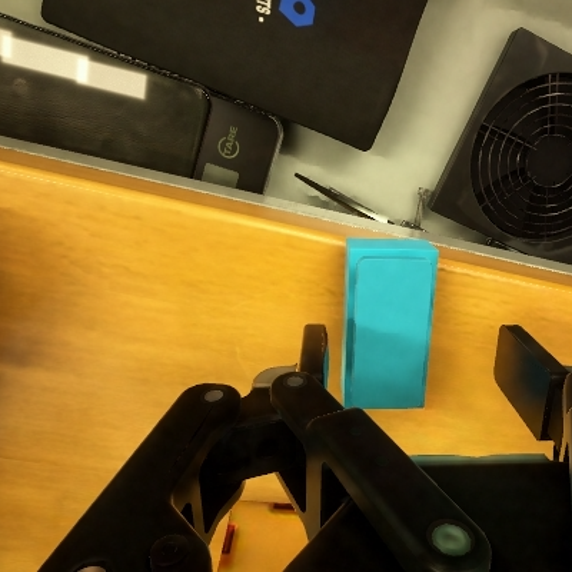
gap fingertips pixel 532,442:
10 cm
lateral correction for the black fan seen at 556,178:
13 cm to the right
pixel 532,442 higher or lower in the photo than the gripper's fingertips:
Lower
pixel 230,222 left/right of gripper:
Left
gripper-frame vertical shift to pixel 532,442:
6 cm down
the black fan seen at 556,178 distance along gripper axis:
17 cm
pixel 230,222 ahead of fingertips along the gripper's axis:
3 cm
